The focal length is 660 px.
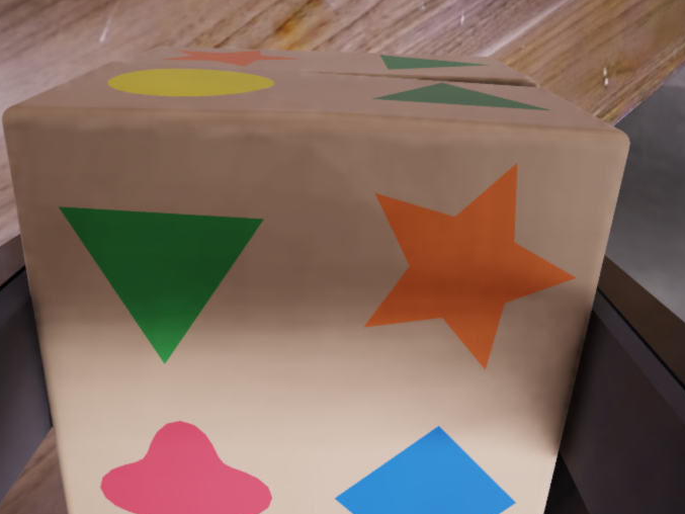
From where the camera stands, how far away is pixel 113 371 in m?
0.060

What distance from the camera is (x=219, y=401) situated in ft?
0.199

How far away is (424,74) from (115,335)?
44mm

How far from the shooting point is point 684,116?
104.0 centimetres

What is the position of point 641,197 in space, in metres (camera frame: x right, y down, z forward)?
(0.550, -0.109, 1.202)

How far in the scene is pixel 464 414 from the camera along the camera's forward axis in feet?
0.201

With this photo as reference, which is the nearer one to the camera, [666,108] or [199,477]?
[199,477]

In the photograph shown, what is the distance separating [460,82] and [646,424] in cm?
4.2

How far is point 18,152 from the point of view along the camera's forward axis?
52 mm

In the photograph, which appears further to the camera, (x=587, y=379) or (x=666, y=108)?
(x=666, y=108)

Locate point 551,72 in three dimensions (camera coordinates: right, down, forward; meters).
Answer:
(0.131, -0.116, 0.412)

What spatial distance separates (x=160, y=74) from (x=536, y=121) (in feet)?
0.117

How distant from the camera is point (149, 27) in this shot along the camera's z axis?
25.8cm

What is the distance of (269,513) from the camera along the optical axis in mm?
66

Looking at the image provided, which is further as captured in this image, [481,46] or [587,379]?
[481,46]

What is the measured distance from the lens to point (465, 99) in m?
0.061
